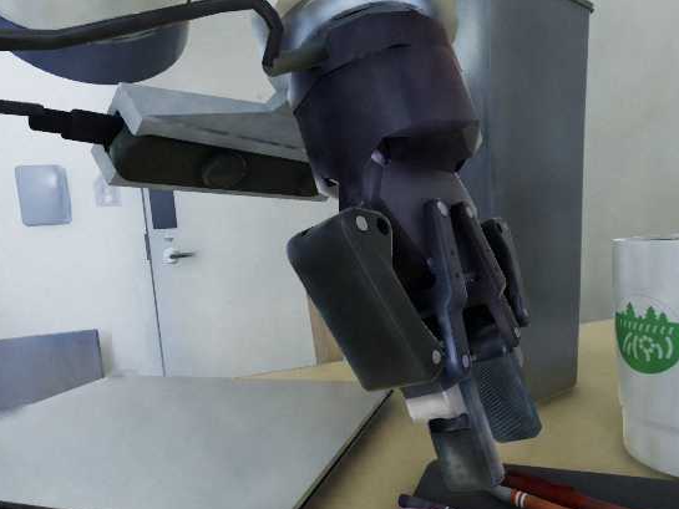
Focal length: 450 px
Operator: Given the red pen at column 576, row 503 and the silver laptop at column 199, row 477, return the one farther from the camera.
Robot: The silver laptop
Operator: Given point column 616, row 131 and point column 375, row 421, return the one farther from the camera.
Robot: Point column 616, row 131
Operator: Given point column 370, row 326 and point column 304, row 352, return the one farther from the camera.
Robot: Point column 304, row 352
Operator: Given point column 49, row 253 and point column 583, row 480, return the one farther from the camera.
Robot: Point column 49, row 253
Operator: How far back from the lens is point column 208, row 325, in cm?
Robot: 188.3 cm
